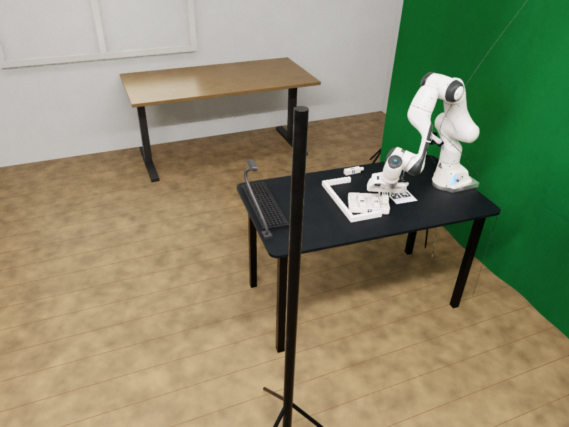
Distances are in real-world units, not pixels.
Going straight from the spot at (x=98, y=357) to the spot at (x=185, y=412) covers 2.0 ft.
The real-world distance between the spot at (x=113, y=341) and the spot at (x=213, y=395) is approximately 2.3 ft.
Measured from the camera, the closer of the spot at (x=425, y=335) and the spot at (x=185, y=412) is the spot at (x=185, y=412).
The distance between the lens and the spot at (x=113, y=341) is 9.0 ft.
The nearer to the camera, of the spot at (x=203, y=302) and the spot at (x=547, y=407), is the spot at (x=547, y=407).
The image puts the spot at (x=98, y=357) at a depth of 8.7 ft.
